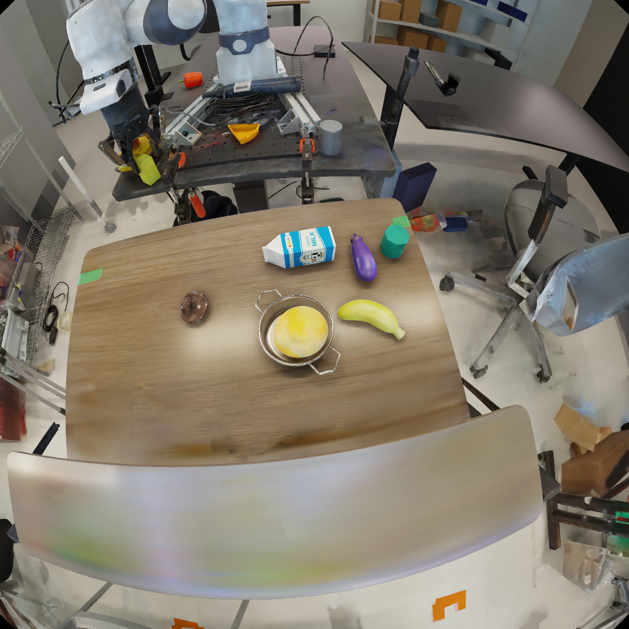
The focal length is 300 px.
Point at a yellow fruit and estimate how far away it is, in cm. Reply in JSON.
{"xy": [295, 328], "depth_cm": 35.0}
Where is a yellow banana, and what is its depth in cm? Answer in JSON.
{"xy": [385, 324], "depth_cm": 39.7}
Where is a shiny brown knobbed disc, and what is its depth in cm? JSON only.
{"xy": [198, 311], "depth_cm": 40.9}
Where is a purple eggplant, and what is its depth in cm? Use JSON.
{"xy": [366, 269], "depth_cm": 42.1}
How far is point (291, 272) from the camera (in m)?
0.452
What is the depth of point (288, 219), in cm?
49.3
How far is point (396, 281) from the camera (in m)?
0.450
